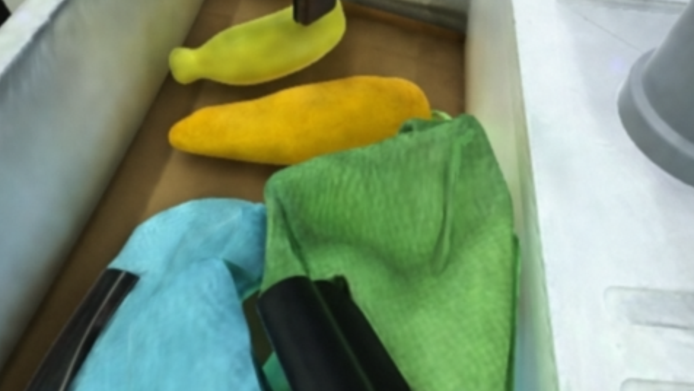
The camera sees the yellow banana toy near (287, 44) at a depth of 0.24 m.
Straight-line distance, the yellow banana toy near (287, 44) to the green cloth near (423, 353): 0.17 m.
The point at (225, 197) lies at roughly 0.22 m from the camera.
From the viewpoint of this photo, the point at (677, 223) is 0.11 m away.
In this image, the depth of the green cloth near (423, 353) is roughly 0.11 m.
